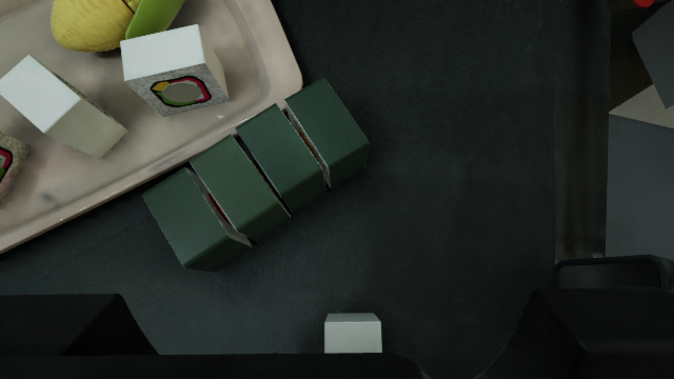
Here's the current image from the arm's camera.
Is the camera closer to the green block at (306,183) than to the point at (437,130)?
yes

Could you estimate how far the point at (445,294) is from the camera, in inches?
Somewhere near 6.8 in.

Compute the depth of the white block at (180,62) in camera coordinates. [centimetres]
16.1 cm.

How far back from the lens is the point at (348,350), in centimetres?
It's roughly 13.1 cm from the lens.

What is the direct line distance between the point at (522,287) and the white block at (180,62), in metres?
Just about 0.191 m.

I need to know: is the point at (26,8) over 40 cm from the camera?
no

